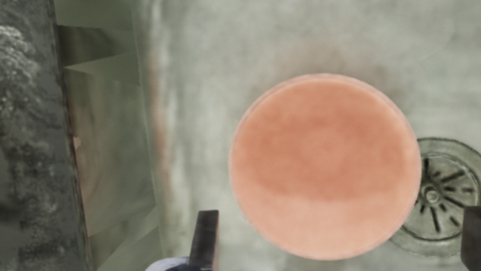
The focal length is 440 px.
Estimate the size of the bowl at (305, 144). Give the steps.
Real span ~ 14.9 cm
Opposite edges: (228, 166), (421, 166)
Apparent span = 421 - 228 = 193 px
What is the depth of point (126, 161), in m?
0.374
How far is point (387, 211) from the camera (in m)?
0.364
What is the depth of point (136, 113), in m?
0.400
